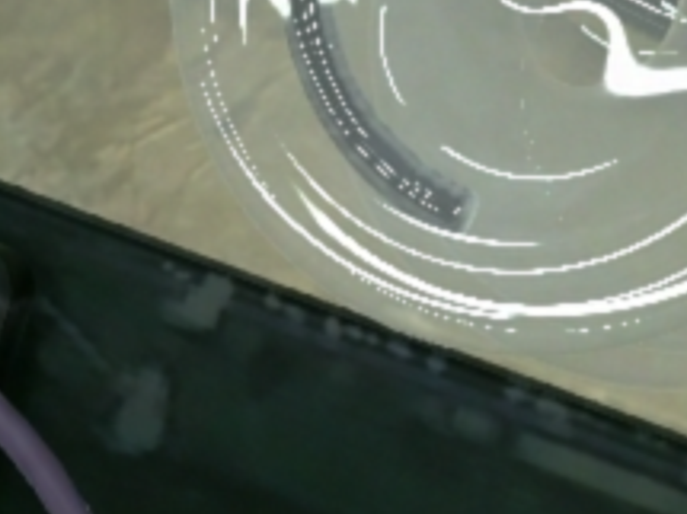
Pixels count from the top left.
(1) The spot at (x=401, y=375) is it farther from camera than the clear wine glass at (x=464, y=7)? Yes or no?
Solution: Yes.
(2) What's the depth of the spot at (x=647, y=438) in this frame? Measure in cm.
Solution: Approximately 37.1 cm.
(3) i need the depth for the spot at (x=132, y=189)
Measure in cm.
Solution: Approximately 41.6 cm.
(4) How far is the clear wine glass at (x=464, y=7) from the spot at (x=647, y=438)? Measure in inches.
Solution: Approximately 9.6 in.
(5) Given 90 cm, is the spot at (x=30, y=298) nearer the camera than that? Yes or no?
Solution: Yes.
